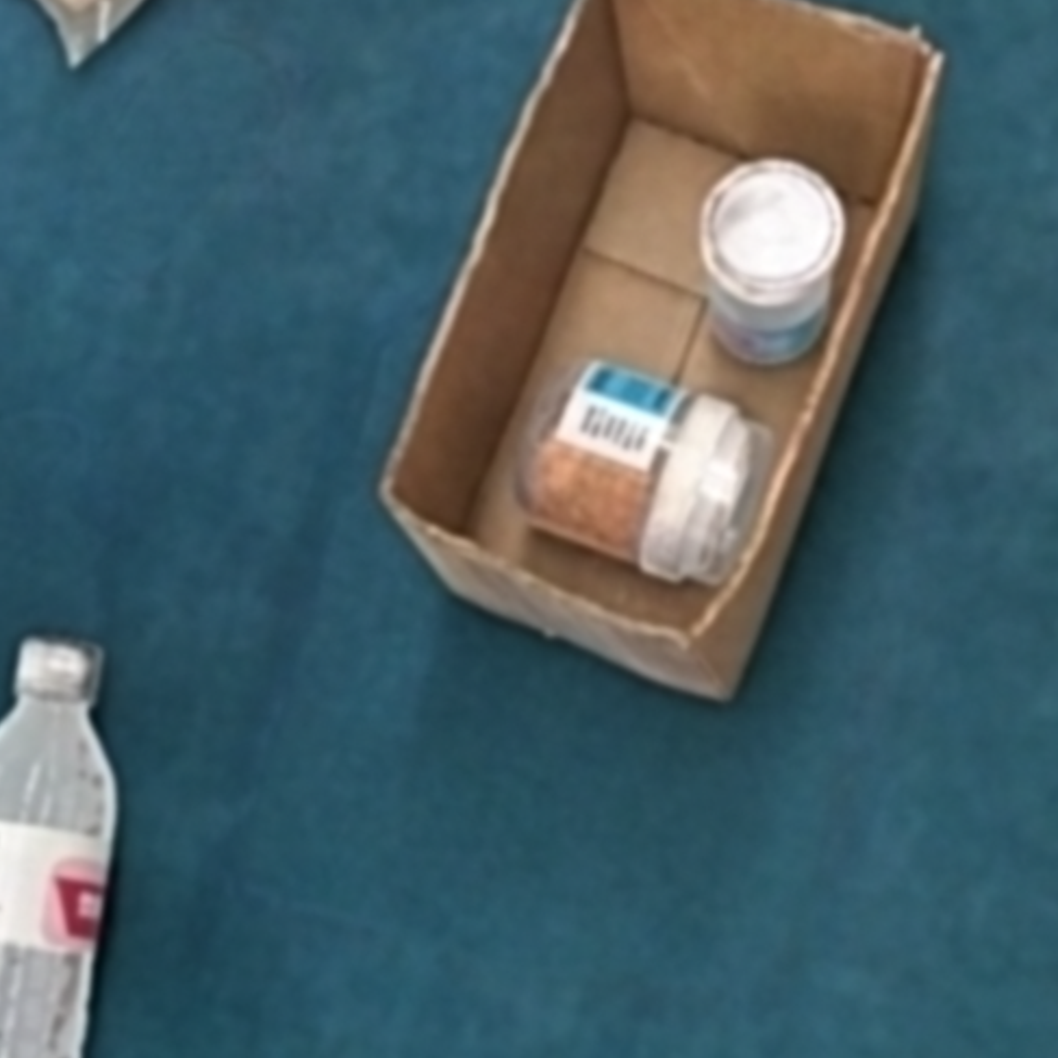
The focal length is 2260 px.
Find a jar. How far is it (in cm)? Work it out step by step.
Position in the image: (585, 422)
Opposite edges: (567, 538), (627, 371)
Apparent size = √((627 − 567)² + (538 − 371)²) = 177 px
Physical size ≈ 6.8 cm
Depth = focal length × physical size / apparent size = 2260 × 6.8 / 177 = 86.8 cm
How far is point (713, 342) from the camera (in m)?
0.928
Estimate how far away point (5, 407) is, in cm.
97.5
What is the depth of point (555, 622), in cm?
85.1
